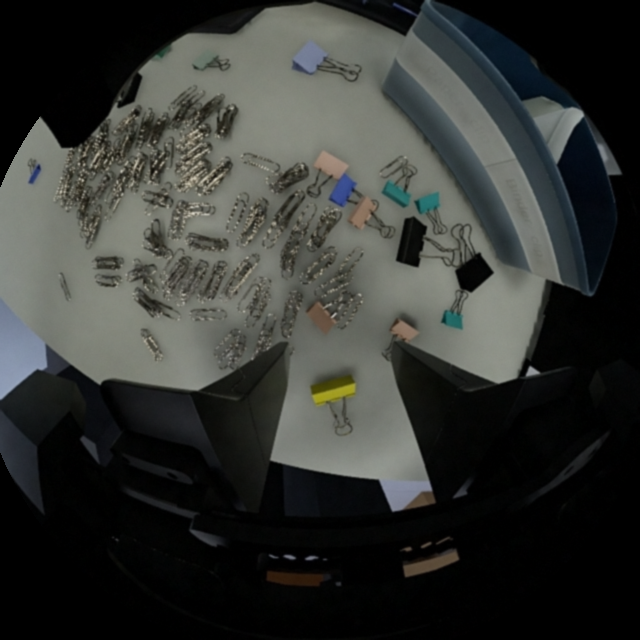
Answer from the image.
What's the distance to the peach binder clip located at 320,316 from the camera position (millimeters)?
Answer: About 163 millimeters
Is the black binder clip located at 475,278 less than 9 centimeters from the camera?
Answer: No
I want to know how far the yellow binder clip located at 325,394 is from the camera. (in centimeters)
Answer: About 17.4 centimeters
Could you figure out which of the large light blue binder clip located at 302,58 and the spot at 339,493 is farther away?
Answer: The spot at 339,493
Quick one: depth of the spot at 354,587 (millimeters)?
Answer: About 11 millimeters
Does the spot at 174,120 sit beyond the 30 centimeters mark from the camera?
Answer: No
